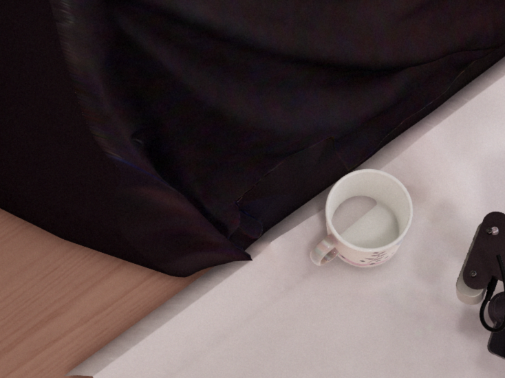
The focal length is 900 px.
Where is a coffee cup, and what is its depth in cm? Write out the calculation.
Position in the image: (365, 234)
Edges: (352, 265), (381, 170)
Apparent span = sqrt((381 - 352)**2 + (265 - 170)**2) = 99 px
Physical span ~ 10.4 cm
Depth = focal length * physical span / apparent span = 900 * 10.4 / 99 = 94.5 cm
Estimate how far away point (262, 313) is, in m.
0.93
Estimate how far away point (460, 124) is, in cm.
94.6
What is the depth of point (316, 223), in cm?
92.8
